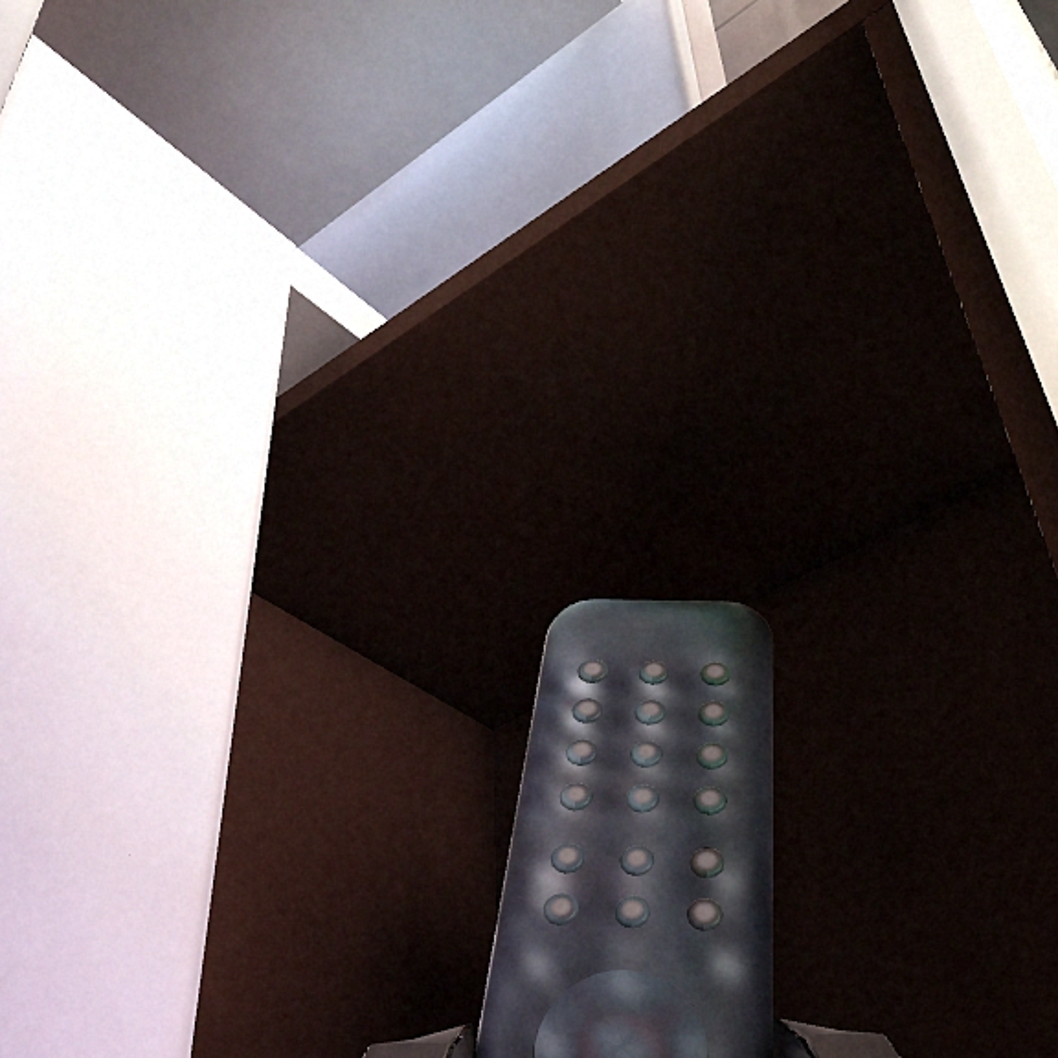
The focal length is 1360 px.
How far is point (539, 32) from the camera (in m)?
0.751
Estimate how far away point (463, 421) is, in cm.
36.7
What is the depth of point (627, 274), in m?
0.332
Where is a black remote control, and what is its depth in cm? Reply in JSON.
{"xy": [684, 693], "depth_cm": 26.1}
